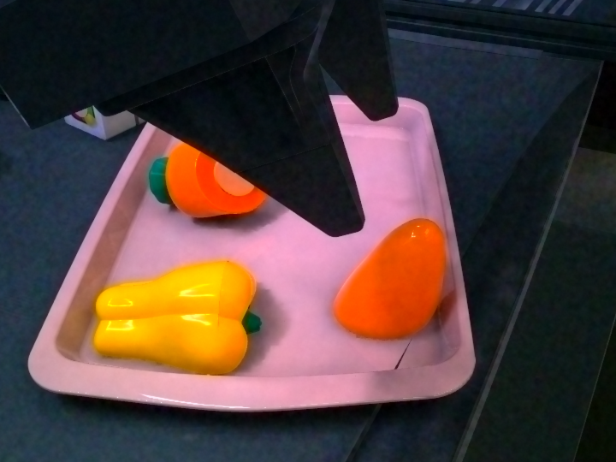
what is distance of the orange toy food seen at [376, 297] to the camera
I need it in millimeters. Spell it out. Two hundred fifty-two millimetres
How distant is the bell pepper seen at [145, 315] from the orange toy food seen at [376, 297] in millimeters? Spell it out. Eighty millimetres
distance camera the bell pepper seen at [145, 315]
I need it in millimeters. Spell it out. Two hundred fifty-one millimetres
How far into the scene is pixel [147, 11], counting from the camera in millimeters? Spell it out. One hundred twenty-two millimetres
